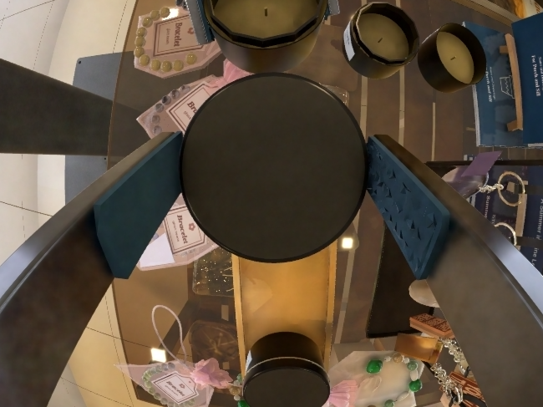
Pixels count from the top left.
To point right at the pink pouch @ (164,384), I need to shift 0.136 m left and 0.286 m down.
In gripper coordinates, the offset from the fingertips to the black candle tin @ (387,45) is 0.101 m right, 0.051 m up and 0.161 m forward.
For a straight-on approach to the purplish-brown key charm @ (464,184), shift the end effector 0.132 m right and 0.041 m down.
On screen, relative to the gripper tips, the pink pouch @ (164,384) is lower.
